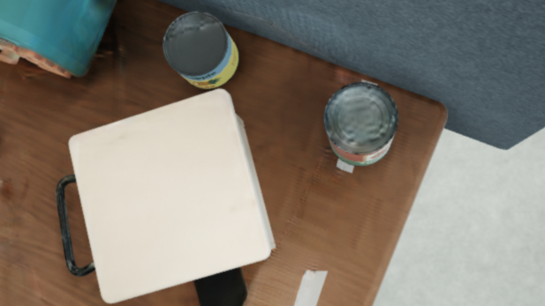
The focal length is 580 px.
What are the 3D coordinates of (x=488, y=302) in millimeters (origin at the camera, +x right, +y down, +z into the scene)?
(423, 295, 1144)

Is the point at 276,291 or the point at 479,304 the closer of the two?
the point at 276,291

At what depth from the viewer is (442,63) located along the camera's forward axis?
465 millimetres

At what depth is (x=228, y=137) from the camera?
488 mm

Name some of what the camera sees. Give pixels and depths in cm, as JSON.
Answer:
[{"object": "cream box", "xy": [170, 175], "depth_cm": 49.1}, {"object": "drawer", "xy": [69, 252], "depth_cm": 56.1}, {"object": "tin can", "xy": [211, 55], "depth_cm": 55.4}]

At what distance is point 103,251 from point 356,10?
284mm

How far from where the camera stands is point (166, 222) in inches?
19.14

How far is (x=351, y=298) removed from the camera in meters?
0.551

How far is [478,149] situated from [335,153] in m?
0.718

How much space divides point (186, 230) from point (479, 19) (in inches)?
10.83

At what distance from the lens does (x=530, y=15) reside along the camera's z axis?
32.8 centimetres

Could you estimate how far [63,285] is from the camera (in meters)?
0.597

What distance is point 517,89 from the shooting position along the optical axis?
45.2 centimetres

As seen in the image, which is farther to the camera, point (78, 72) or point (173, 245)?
point (78, 72)

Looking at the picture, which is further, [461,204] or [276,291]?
[461,204]

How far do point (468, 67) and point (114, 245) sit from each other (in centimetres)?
32.0

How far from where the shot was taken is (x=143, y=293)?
18.94 inches

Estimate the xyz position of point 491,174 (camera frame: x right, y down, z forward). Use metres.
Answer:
(0.442, 0.043, 1.178)
